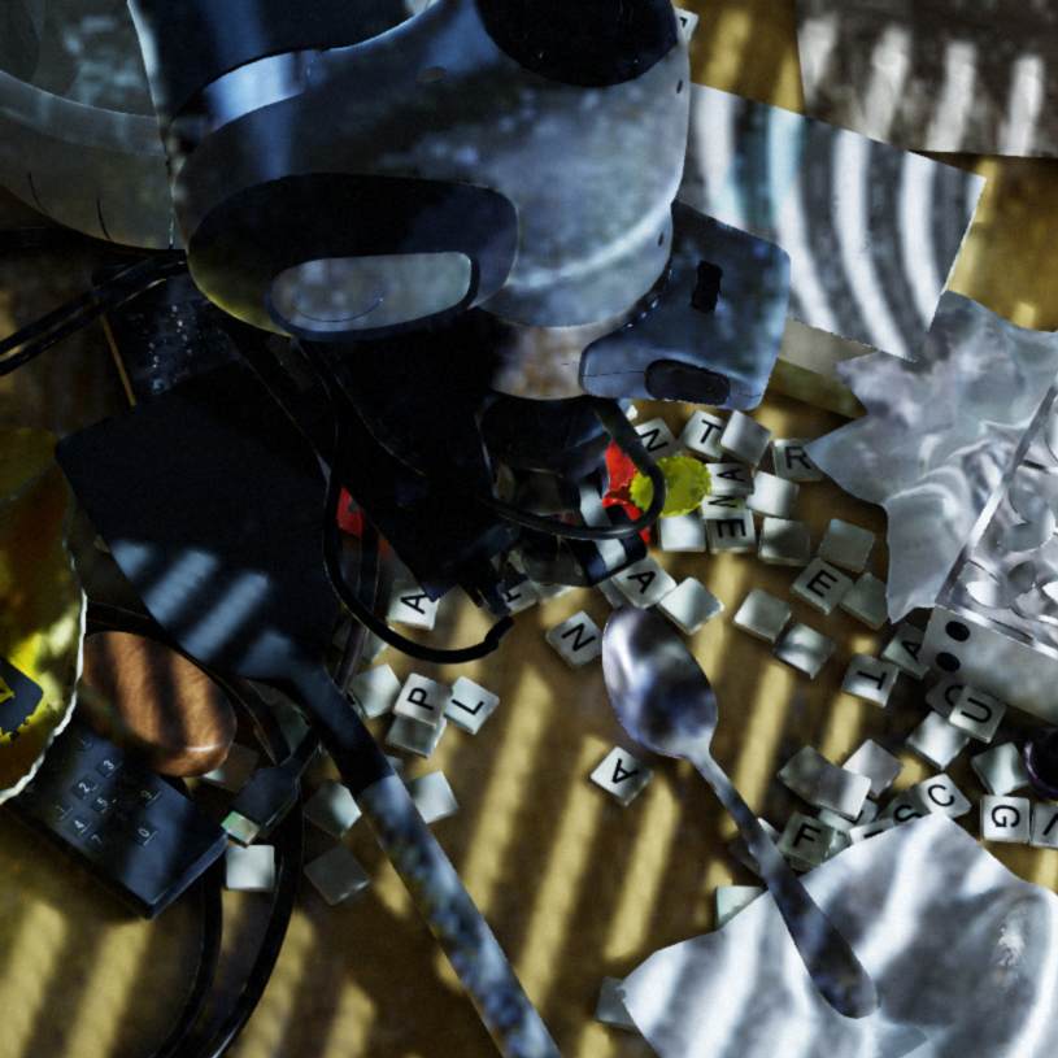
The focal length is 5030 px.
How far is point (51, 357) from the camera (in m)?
2.018
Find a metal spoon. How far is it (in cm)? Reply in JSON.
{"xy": [666, 709], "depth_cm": 195.9}
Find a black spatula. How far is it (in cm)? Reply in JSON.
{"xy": [264, 605], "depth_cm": 194.2}
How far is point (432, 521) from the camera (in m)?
1.774
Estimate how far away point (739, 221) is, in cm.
204.7
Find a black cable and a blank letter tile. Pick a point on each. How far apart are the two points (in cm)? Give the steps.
Black cable: pixel (253, 802), depth ≈ 189.3 cm
Blank letter tile: pixel (845, 786), depth ≈ 194.1 cm
Gap across the image ≈ 22.4 cm
Depth gap = 194.1 − 189.3 = 4.8 cm
Total distance = √(gap across the image² + depth gap²) = √(22.4² + 4.8²) = 22.9 cm
